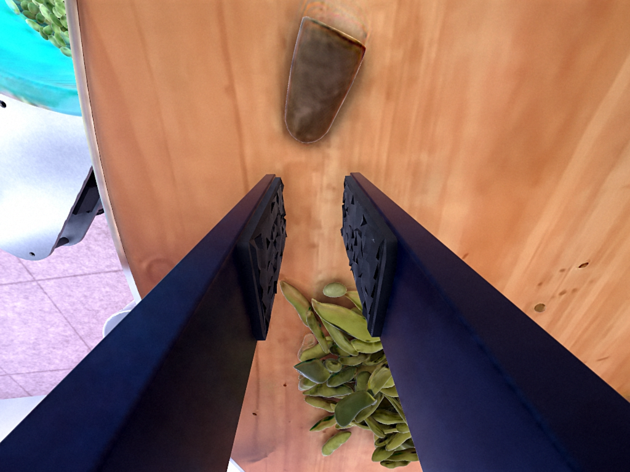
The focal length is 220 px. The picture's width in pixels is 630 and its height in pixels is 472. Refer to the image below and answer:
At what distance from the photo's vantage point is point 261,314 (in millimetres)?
47

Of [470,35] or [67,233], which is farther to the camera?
[67,233]

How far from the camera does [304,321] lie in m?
0.142

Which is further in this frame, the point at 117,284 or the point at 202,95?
the point at 117,284

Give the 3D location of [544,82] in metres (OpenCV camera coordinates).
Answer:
(0.097, -0.065, 0.094)

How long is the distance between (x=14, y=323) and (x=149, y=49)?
6.184ft

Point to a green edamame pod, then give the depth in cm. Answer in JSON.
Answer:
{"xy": [330, 445], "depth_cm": 20.2}

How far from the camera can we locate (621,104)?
0.321 feet

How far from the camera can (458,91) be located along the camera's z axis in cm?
9.6

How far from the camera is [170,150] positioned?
0.347ft

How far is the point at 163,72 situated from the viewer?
0.306ft

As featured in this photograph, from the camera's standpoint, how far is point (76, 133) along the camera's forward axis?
0.453 meters

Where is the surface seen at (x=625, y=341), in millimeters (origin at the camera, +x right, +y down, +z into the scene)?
(218, 74, 157)

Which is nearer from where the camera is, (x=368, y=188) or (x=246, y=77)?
(x=368, y=188)

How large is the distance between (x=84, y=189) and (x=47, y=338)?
126.8 cm

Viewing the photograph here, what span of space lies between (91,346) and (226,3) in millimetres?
1770

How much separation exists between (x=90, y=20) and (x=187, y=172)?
62 mm

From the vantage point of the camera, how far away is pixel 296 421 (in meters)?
0.200
